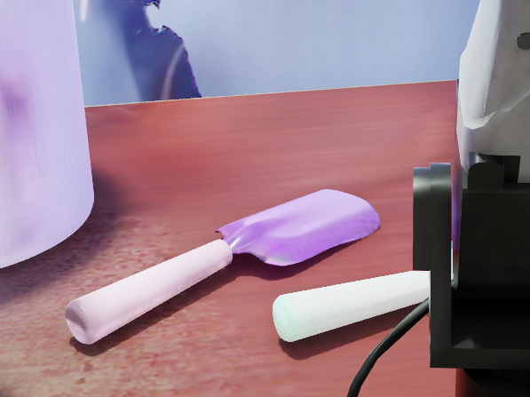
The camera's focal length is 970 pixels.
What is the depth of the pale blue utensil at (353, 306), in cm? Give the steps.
Actual size ≈ 2.1 cm
Opposite edges: (348, 282), (356, 321)
Apparent size = √((356 - 348)² + (321 - 282)²) = 40 px
Depth = focal length × actual size / apparent size = 970 × 2.1 / 40 = 50.9 cm
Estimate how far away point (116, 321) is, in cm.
50.6
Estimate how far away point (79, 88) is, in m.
0.602
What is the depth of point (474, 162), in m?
0.295
